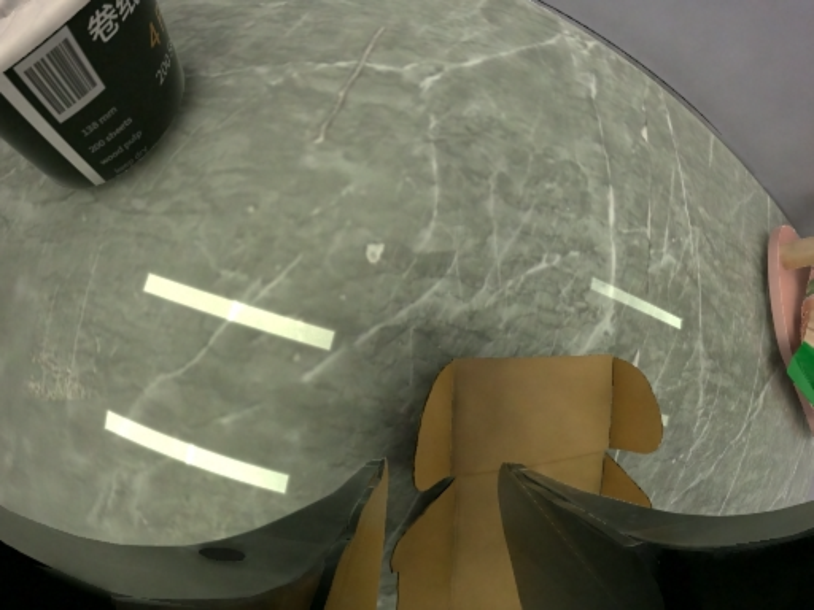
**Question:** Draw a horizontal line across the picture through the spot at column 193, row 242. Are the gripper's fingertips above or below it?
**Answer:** Below

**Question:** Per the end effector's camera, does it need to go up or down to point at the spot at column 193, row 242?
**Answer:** Up

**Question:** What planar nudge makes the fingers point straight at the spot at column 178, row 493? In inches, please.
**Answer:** 5 in to the left, then 2 in down

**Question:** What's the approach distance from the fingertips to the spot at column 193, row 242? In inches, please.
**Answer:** 3 in

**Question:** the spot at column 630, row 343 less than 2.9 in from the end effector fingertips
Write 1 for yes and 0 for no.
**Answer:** 0

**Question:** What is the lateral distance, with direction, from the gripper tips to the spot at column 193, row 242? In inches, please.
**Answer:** 4 in to the left

